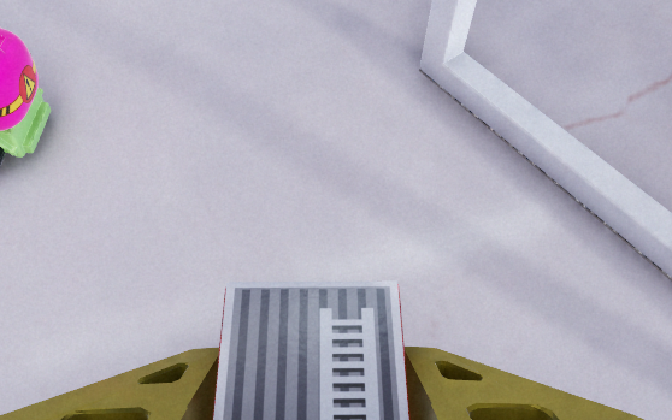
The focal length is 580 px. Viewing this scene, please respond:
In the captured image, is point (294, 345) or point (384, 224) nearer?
point (294, 345)

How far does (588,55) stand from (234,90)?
0.399ft

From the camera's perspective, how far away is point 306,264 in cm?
15.9

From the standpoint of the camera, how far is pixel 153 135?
0.594 feet

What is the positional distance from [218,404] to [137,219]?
101 mm

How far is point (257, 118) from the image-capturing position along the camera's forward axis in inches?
7.29

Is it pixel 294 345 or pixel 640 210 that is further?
pixel 640 210

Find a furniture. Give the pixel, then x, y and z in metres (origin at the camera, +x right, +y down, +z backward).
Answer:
(648, 238), at (0.083, 0.008, -0.156)

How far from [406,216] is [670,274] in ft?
0.233

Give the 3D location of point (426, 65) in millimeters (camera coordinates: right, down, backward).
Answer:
(30, -47, -192)

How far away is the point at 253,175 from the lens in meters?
0.174

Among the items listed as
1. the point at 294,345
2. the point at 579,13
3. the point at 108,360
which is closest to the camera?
the point at 294,345

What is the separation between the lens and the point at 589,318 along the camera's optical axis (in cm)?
15.2

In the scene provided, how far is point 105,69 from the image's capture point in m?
0.195

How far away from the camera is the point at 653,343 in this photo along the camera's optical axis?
14.9cm

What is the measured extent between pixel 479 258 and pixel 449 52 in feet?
0.217

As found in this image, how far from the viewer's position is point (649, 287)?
15.7 cm

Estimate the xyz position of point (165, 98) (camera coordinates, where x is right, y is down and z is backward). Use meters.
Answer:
(-0.056, -0.037, -0.189)
